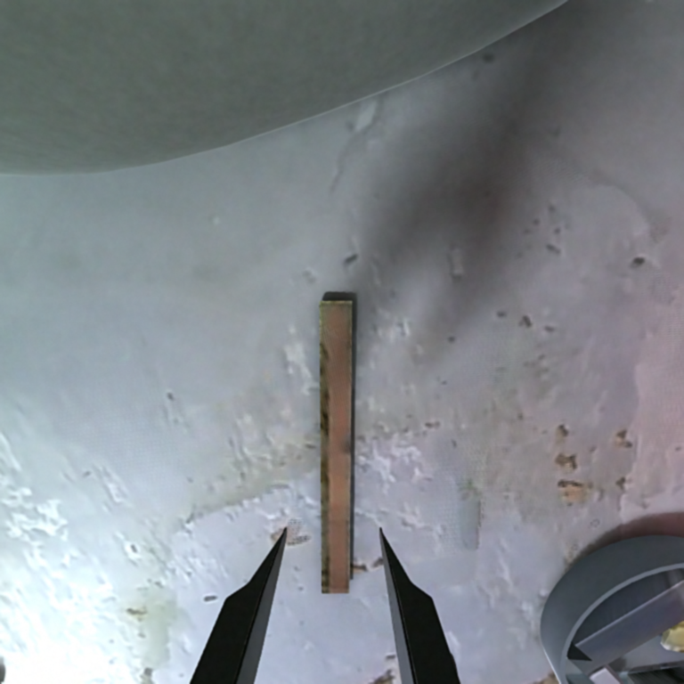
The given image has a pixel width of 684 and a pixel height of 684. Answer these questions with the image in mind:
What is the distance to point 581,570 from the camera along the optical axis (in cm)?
18.2

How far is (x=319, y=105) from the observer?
0.286 ft

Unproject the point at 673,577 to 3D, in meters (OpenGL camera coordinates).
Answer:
(0.251, -0.178, -0.170)

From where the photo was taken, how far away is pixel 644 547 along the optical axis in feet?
0.57

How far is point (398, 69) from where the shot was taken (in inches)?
3.21

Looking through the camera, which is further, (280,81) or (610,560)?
(610,560)

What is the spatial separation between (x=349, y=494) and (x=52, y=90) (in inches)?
8.91

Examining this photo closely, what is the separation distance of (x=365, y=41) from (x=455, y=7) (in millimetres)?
27

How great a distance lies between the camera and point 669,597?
16.9 cm

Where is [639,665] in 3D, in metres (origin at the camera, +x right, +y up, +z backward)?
(0.261, -0.284, -0.198)

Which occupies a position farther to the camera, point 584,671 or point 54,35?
point 584,671

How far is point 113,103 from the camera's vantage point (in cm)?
6.3

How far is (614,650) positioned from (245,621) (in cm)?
30.8

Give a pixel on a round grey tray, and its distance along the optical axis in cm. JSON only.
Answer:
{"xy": [558, 622], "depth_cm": 17.9}

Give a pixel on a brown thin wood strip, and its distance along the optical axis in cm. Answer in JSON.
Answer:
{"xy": [339, 365], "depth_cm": 15.6}

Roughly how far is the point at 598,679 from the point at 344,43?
0.43 m

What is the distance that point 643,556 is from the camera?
0.17 meters

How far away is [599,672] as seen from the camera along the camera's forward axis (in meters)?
0.18

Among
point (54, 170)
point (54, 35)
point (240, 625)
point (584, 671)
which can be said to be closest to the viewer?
point (54, 35)
